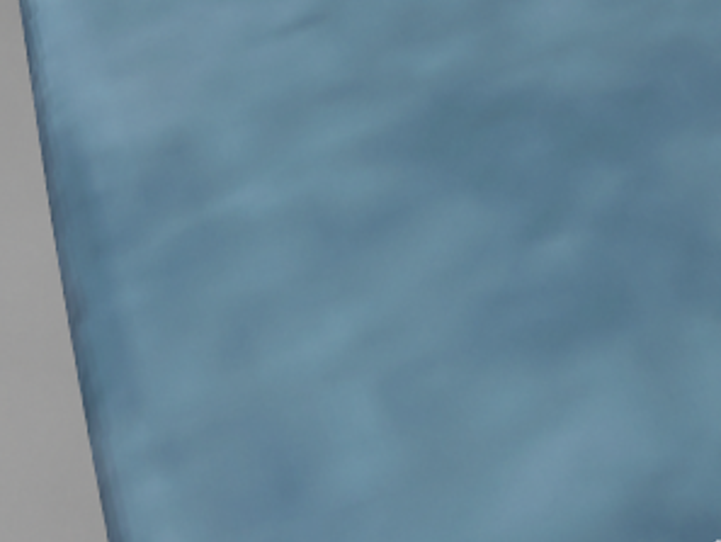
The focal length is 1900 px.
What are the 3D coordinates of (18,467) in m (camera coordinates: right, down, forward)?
(-0.228, 0.131, 1.252)

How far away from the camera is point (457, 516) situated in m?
0.227

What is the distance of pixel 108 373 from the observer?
0.836 feet

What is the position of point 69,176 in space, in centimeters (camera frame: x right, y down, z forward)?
(-4.4, -1.4, 28.6)

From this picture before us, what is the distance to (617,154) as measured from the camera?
0.266 meters

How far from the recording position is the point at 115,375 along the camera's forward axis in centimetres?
25.4

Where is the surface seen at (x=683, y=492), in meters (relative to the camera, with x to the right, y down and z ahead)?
(0.038, 0.026, 0.224)

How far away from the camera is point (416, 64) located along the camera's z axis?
288 mm

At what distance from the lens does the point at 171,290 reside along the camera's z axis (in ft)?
0.862

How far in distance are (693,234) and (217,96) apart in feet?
0.260

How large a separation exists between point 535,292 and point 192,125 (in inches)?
2.59

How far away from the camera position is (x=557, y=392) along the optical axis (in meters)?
0.238

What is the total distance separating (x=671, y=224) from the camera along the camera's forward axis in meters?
0.255

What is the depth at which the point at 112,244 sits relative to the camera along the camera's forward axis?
272 mm
